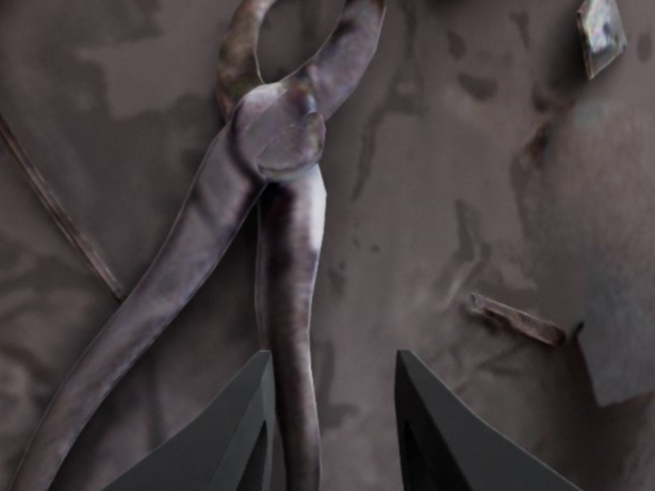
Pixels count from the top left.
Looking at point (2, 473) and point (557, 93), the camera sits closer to point (2, 473).
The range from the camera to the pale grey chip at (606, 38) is 18.1 centimeters.
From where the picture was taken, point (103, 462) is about 13.1 centimeters away.
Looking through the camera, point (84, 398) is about 11.5 centimeters away.
